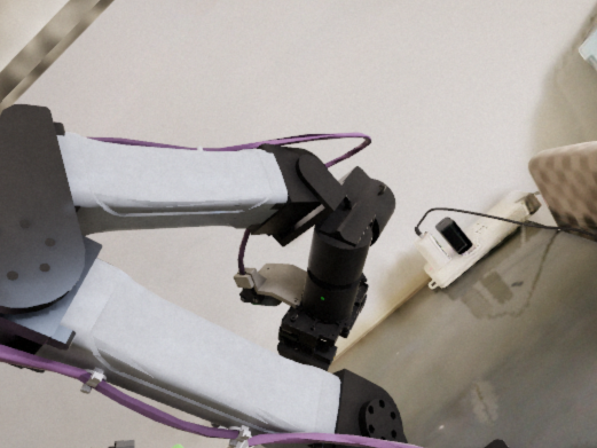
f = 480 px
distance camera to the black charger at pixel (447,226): 74.6 cm
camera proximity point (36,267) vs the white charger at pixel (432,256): point (36,267)
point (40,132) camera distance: 29.2 cm
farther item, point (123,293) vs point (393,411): point (393,411)
